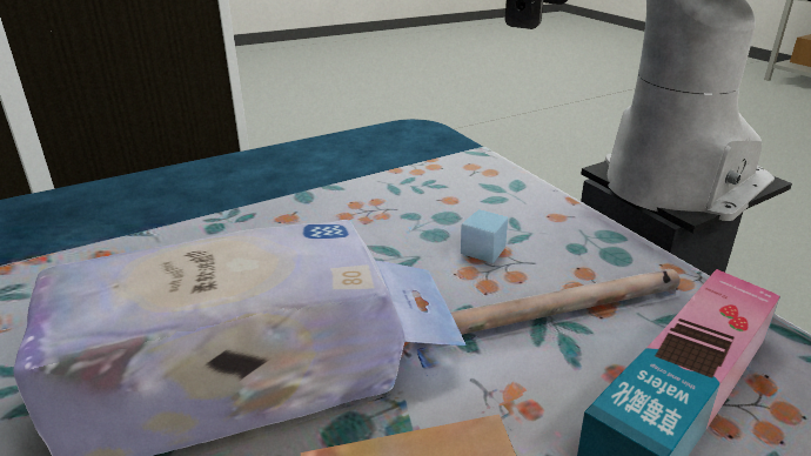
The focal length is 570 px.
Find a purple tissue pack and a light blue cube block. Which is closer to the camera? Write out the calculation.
Purple tissue pack: at (235, 356), depth ≈ 34.9 cm
Light blue cube block: at (490, 243), depth ≈ 55.2 cm
Comparison: 34.9 < 55.2
Answer: purple tissue pack
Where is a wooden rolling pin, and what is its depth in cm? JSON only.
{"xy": [480, 322], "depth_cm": 46.3}
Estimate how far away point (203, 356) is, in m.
0.341
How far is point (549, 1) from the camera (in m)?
0.433
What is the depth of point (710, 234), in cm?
68.7
